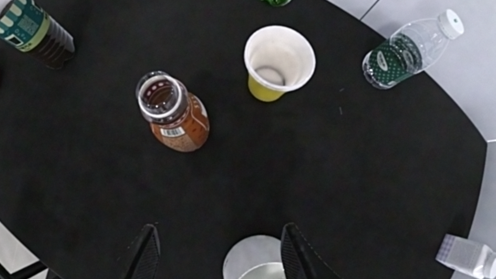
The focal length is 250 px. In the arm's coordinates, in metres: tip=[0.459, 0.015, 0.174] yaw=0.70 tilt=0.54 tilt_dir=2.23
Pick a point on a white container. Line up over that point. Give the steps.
White container: at (453, 249)
Going straight down, the gripper lands at: (220, 201)
Gap right in the picture ~ 0.403 m
Gap up in the picture ~ -0.103 m
Picture right, in the arm's axes = (cos(yaw), sin(yaw)) = (cos(0.70), sin(0.70)) = (0.765, 0.644)
Picture up, in the arm's axes = (-sin(yaw), cos(yaw)) = (-0.644, 0.765)
Move = gap right * picture right + gap up * picture up = 0.403 * (0.765, 0.644) + (-0.103) * (-0.644, 0.765) = (0.375, 0.181) m
New position = tip + move = (0.459, 0.015) + (0.375, 0.181) = (0.834, 0.196) m
Distance to move = sqrt(0.375**2 + 0.181**2) = 0.416 m
Lined up before the move (within 0.02 m)? 0.416 >= 0.02, so no
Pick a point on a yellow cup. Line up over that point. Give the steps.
Yellow cup: at (272, 57)
Going straight down, the gripper lands at: (220, 201)
Gap right in the picture ~ 0.065 m
Gap up in the picture ~ 0.180 m
Picture right, in the arm's axes = (cos(yaw), sin(yaw)) = (cos(0.70), sin(0.70)) = (0.765, 0.644)
Picture up, in the arm's axes = (-sin(yaw), cos(yaw)) = (-0.644, 0.765)
Move = gap right * picture right + gap up * picture up = 0.065 * (0.765, 0.644) + 0.180 * (-0.644, 0.765) = (-0.066, 0.180) m
New position = tip + move = (0.459, 0.015) + (-0.066, 0.180) = (0.393, 0.195) m
Distance to move = sqrt((-0.066)**2 + 0.180**2) = 0.192 m
Lined up before the move (within 0.02 m)? 0.192 >= 0.02, so no
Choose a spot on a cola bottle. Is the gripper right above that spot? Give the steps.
Cola bottle: at (47, 47)
Going straight down, the gripper lands at: (220, 201)
Gap right in the picture ~ -0.237 m
Gap up in the picture ~ 0.203 m
Picture right, in the arm's axes = (cos(yaw), sin(yaw)) = (cos(0.70), sin(0.70)) = (0.765, 0.644)
Picture up, in the arm's axes = (-sin(yaw), cos(yaw)) = (-0.644, 0.765)
Move = gap right * picture right + gap up * picture up = -0.237 * (0.765, 0.644) + 0.203 * (-0.644, 0.765) = (-0.312, 0.003) m
New position = tip + move = (0.459, 0.015) + (-0.312, 0.003) = (0.147, 0.018) m
Distance to move = sqrt((-0.312)**2 + 0.003**2) = 0.312 m
Lined up (within 0.02 m)? 0.312 >= 0.02, so no
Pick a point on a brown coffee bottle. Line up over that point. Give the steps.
Brown coffee bottle: at (157, 97)
Going straight down, the gripper lands at: (220, 201)
Gap right in the picture ~ -0.054 m
Gap up in the picture ~ 0.100 m
Picture right, in the arm's axes = (cos(yaw), sin(yaw)) = (cos(0.70), sin(0.70)) = (0.765, 0.644)
Picture up, in the arm's axes = (-sin(yaw), cos(yaw)) = (-0.644, 0.765)
Move = gap right * picture right + gap up * picture up = -0.054 * (0.765, 0.644) + 0.100 * (-0.644, 0.765) = (-0.106, 0.042) m
New position = tip + move = (0.459, 0.015) + (-0.106, 0.042) = (0.353, 0.057) m
Distance to move = sqrt((-0.106)**2 + 0.042**2) = 0.114 m
Lined up before the move (within 0.02 m)? 0.114 >= 0.02, so no
